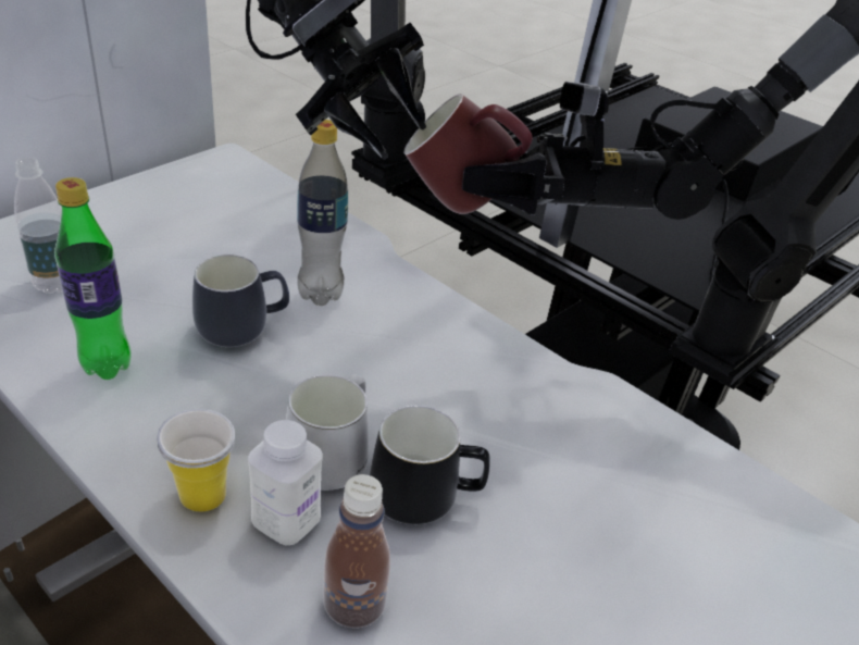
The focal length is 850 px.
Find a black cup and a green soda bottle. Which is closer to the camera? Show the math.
Black cup: at (432, 479), depth ~ 83.0 cm
Green soda bottle: at (100, 330), depth ~ 95.6 cm
Comparison: 83.0 < 95.6
Closer to the camera: black cup
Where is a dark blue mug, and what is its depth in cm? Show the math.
Pixel: (219, 280)
Opposite edges: (192, 300), (288, 300)
Size in the image = 288 - 192 = 96 px
Real size ~ 12.7 cm
Distance = focal length * real size / size in the image = 850 * 12.7 / 96 = 112.4 cm
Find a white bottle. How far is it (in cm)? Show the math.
Pixel: (291, 503)
Opposite edges: (251, 493), (320, 492)
Size in the image = sqrt((320 - 251)**2 + (493 - 492)**2) = 69 px
Real size ~ 6.8 cm
Distance = focal length * real size / size in the image = 850 * 6.8 / 69 = 83.8 cm
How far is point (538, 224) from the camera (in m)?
1.32
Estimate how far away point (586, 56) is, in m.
1.10
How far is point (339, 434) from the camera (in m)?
0.85
